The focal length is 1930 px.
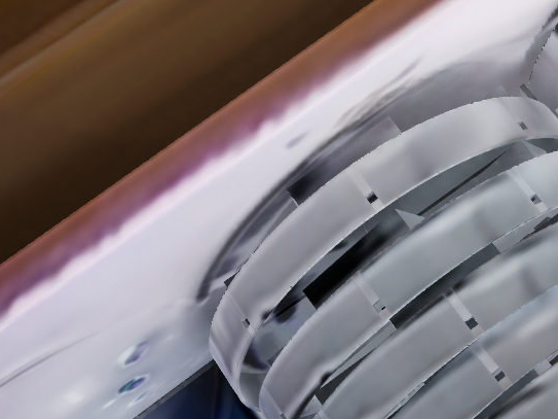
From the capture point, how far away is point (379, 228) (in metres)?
0.443

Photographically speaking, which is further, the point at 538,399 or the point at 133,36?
the point at 133,36

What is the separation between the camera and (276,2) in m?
0.594

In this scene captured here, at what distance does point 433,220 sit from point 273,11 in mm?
178

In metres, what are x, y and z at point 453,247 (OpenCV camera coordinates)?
(0.039, 0.009, 0.432)

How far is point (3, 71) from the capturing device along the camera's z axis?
0.512m

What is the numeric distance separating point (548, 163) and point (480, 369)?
0.178 feet

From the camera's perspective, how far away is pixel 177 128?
62.4 centimetres

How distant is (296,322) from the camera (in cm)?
49.8

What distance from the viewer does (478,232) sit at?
1.422 feet

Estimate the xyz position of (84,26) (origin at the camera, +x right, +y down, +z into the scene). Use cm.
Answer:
(-5.2, -4.9, 52.2)

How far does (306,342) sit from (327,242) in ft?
0.080

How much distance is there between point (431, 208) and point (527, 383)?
0.071 meters

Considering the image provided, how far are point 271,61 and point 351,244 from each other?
6.44 inches

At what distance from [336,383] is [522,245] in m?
0.060

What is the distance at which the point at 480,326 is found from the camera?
16.82 inches

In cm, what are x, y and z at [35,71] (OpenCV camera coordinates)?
(-6.6, -3.7, 52.4)

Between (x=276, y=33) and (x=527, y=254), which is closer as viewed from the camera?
(x=527, y=254)

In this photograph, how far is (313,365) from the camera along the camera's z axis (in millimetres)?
444

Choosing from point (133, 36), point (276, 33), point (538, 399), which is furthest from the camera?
point (276, 33)

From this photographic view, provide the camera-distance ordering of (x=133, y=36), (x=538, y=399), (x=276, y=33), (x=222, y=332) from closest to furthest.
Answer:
(x=538, y=399) < (x=222, y=332) < (x=133, y=36) < (x=276, y=33)

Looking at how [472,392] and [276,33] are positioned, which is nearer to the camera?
[472,392]

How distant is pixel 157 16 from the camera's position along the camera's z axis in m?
0.547
